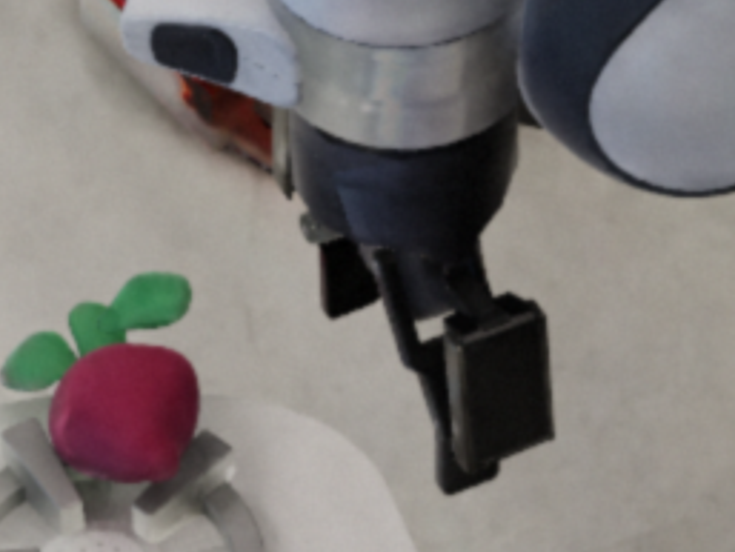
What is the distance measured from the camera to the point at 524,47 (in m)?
1.248

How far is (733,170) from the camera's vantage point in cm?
124.9

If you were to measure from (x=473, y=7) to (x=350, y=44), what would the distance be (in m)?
0.040

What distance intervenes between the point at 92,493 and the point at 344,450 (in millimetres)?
105

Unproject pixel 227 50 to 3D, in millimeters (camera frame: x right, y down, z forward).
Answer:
(-44, -72, 1372)

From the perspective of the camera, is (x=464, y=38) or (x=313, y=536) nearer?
(x=464, y=38)

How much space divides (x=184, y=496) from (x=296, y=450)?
6.3cm

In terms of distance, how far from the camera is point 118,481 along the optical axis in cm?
172.8

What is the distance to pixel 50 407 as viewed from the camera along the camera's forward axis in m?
1.745

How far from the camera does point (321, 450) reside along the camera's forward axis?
69.94 inches

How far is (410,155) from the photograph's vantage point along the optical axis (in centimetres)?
138.2

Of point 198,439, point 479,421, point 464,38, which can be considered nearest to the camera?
point 464,38

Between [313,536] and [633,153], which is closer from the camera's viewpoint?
[633,153]

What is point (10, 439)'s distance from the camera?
174.8cm

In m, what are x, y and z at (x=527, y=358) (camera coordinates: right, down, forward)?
(0.052, 0.027, 1.418)

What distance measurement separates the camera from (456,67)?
134.6 centimetres

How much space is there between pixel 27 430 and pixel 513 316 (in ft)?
1.283
